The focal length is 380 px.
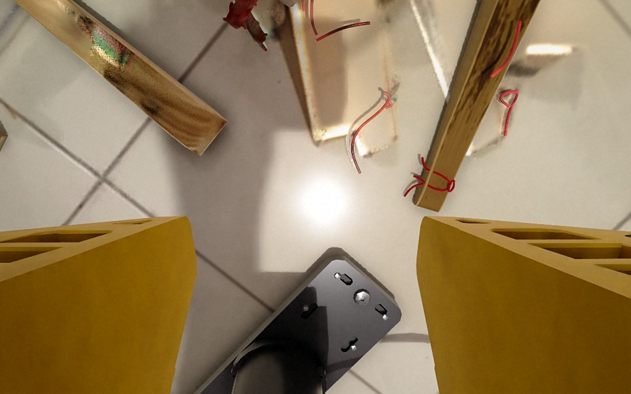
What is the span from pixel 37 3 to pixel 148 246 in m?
0.235

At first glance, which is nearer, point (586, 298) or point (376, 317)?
point (586, 298)

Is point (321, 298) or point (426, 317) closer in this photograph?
point (426, 317)

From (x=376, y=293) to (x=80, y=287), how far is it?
0.799ft

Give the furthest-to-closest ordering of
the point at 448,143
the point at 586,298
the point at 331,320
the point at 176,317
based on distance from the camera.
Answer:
the point at 331,320 → the point at 448,143 → the point at 176,317 → the point at 586,298

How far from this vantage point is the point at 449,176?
255mm

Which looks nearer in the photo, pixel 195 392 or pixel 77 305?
pixel 77 305

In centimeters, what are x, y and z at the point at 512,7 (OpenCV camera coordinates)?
(11.7, -11.3, 22.3)

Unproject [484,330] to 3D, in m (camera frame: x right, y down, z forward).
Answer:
(0.021, 0.017, 0.048)

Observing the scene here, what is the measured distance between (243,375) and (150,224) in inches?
8.55

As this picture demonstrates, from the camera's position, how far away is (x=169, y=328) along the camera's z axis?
67 mm

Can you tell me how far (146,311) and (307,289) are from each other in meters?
0.212

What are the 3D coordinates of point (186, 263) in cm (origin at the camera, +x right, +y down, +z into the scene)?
(-2.6, 1.4, 7.6)

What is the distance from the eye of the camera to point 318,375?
10.46 inches

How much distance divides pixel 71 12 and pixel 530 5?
267mm

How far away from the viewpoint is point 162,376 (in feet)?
0.208

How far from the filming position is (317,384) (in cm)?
25.0

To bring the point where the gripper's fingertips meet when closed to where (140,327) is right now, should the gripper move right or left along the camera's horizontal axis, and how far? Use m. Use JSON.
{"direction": "left", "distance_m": 0.024}

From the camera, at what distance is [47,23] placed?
216 mm

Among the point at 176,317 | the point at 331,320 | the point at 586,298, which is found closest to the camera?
the point at 586,298

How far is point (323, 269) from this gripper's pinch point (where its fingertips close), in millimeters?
185

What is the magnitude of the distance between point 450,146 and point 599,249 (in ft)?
0.708

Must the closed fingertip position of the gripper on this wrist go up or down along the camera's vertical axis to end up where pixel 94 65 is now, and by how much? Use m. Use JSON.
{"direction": "up", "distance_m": 0.085}

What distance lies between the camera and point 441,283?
66mm

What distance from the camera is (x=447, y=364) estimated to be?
0.205 ft

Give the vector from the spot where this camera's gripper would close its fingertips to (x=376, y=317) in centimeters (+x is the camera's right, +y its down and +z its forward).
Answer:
(4.6, 7.9, 19.0)

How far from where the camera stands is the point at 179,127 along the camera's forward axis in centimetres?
22.5
